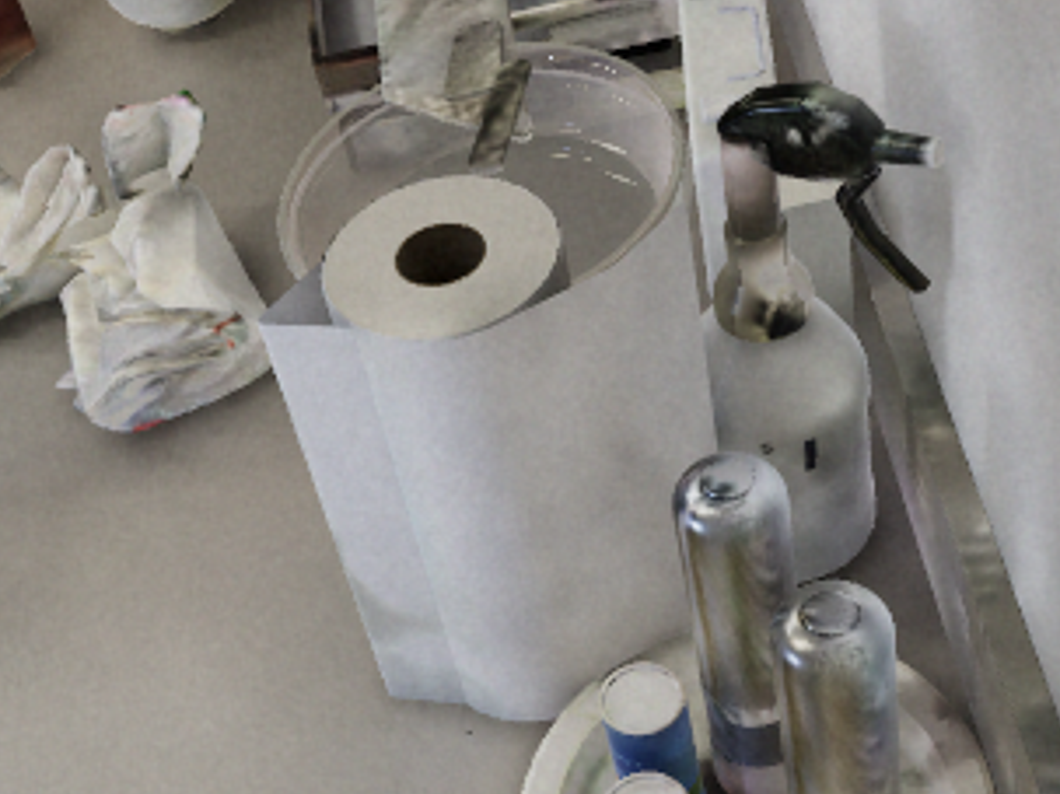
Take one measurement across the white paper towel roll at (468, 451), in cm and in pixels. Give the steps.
True span ≈ 19.8 cm
Opposite edges: (311, 471), (713, 421)
Span in the image = √((713 − 311)² + (471 − 421)²) = 405 px
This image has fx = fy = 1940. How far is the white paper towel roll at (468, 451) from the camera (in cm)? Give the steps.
Distance from the camera = focal length × true span ÷ span in the image = 1940 × 19.8 ÷ 405 = 94.8 cm
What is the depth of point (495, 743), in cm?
101.7
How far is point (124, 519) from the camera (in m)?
1.172
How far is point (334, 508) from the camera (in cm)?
93.5
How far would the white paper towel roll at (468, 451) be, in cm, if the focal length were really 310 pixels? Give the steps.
Distance from the camera = focal length × true span ÷ span in the image = 310 × 19.8 ÷ 405 = 15.2 cm
